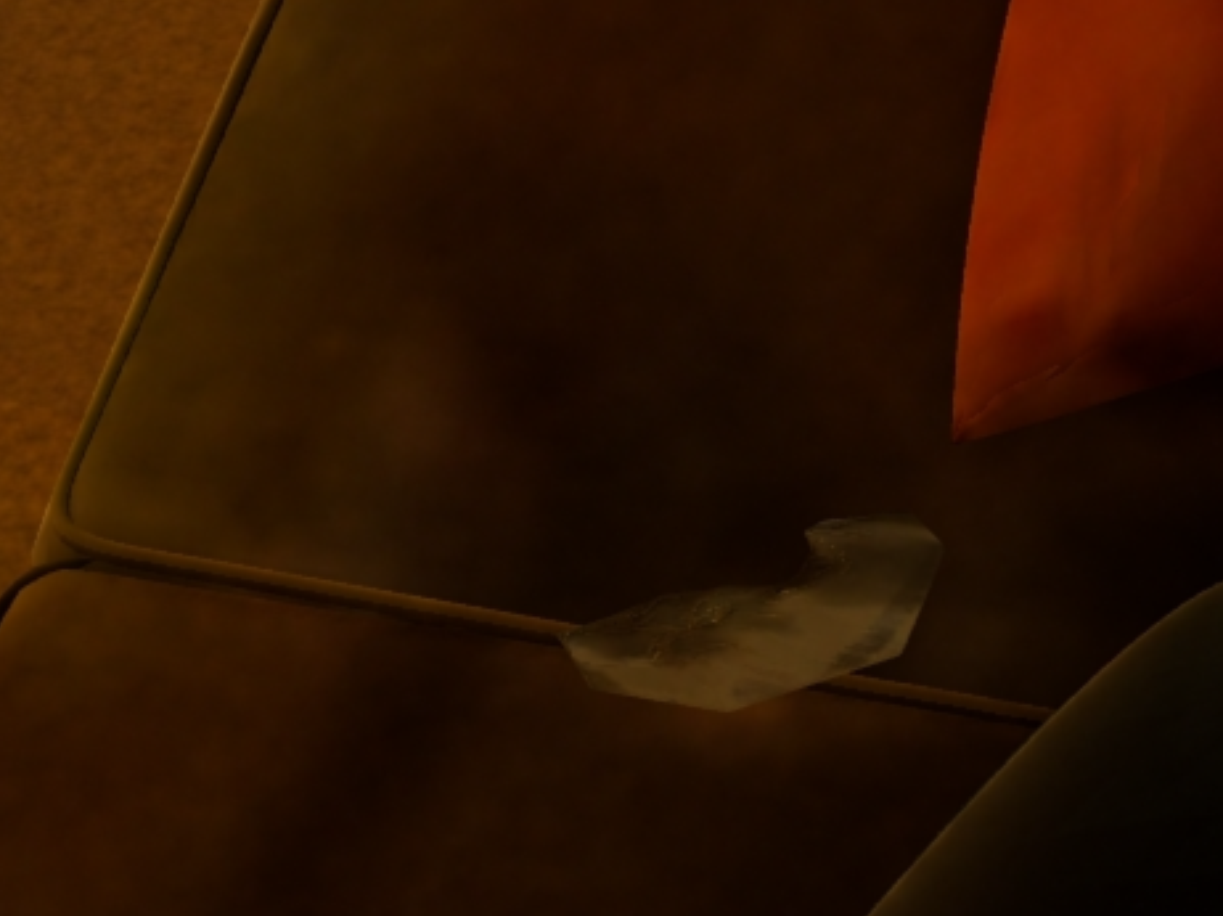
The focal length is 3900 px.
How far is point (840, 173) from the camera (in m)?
1.055
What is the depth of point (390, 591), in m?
0.996
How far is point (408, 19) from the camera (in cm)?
112.2
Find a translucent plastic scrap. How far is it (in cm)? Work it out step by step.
Location: (739, 647)
Edges: (585, 680), (939, 562)
Apparent size = sqrt((939 - 585)^2 + (680 - 562)^2) = 373 px
Actual size ≈ 9.4 cm
Depth = focal length * actual size / apparent size = 3900 * 9.4 / 373 = 98.3 cm
